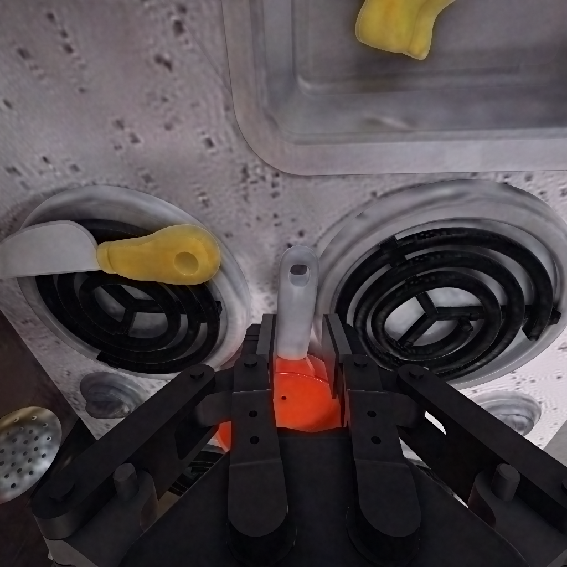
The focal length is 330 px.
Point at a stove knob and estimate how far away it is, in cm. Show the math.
Position in the image: (114, 405)
Opposite edges: (86, 401), (134, 401)
Apparent span = 134 − 86 = 48 px
True span ≈ 3.5 cm
Depth = focal length × true span / apparent span = 330 × 3.5 / 48 = 24.1 cm
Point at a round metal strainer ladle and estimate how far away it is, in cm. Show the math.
Position in the image: (19, 480)
Opposite edges: (31, 406), (31, 486)
Apparent span = 486 − 406 = 80 px
True span ≈ 4.4 cm
Depth = focal length × true span / apparent span = 330 × 4.4 / 80 = 18.2 cm
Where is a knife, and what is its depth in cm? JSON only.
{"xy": [37, 248], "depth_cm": 15.8}
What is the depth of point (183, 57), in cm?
12.6
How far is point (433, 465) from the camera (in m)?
0.108
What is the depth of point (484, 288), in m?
0.153
